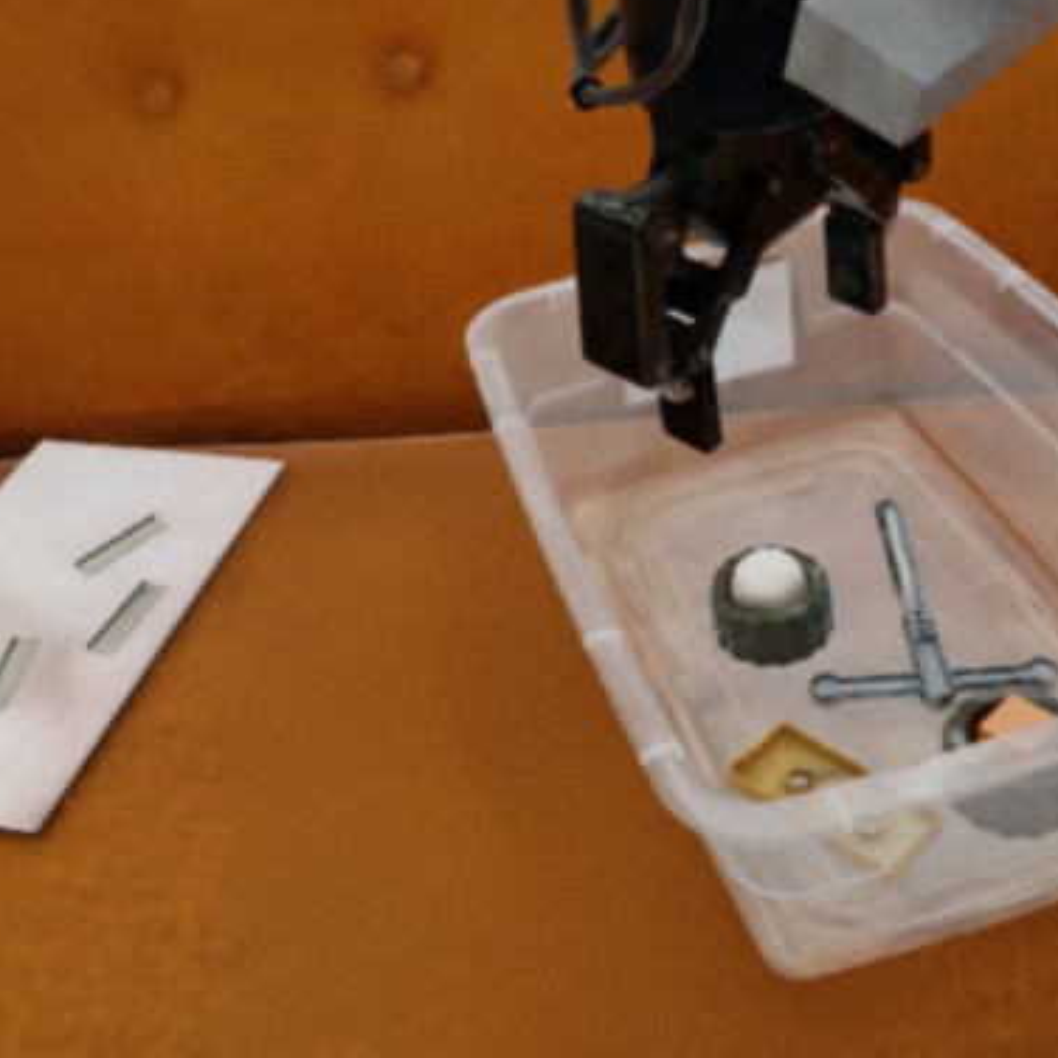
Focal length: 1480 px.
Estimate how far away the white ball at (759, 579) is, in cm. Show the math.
Actual span ≈ 3.6 cm
Edge pixels: (732, 579), (806, 579)
Span in pixels = 806 - 732 = 74 px
Depth = focal length * actual span / span in pixels = 1480 * 3.6 / 74 = 72.0 cm
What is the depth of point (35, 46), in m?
0.975
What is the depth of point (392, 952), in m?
0.642
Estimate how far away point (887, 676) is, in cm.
69.6
